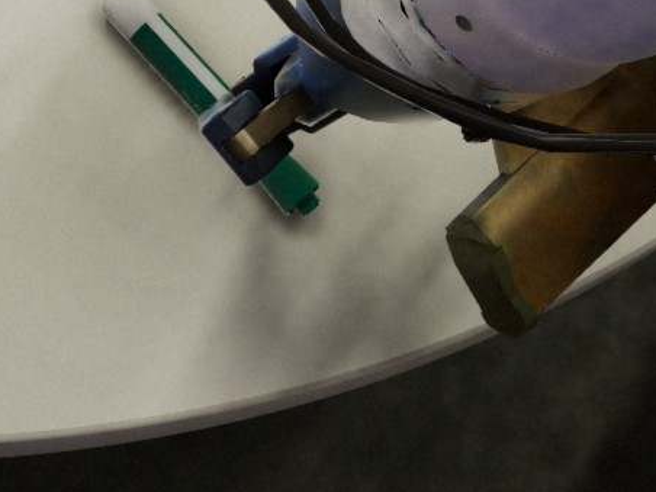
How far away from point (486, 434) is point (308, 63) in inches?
38.11

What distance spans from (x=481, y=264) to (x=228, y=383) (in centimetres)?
20.1

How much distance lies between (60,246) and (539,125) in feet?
0.966

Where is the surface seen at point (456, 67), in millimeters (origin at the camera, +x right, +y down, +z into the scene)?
(39, -54, 686)

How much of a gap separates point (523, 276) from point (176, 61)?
0.787 ft

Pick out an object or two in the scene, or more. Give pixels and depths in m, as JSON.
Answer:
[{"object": "green marker", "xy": [160, 41], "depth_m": 0.921}]

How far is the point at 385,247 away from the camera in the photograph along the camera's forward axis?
939 millimetres

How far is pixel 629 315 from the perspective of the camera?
1772mm

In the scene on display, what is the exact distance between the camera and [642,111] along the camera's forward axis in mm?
754

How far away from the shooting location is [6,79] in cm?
91.7

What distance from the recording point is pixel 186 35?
944mm

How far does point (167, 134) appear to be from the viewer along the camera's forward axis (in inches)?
36.55

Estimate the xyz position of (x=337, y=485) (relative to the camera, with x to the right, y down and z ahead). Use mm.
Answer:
(7, 175, 1666)

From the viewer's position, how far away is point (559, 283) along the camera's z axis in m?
0.743

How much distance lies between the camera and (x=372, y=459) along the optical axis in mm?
1679
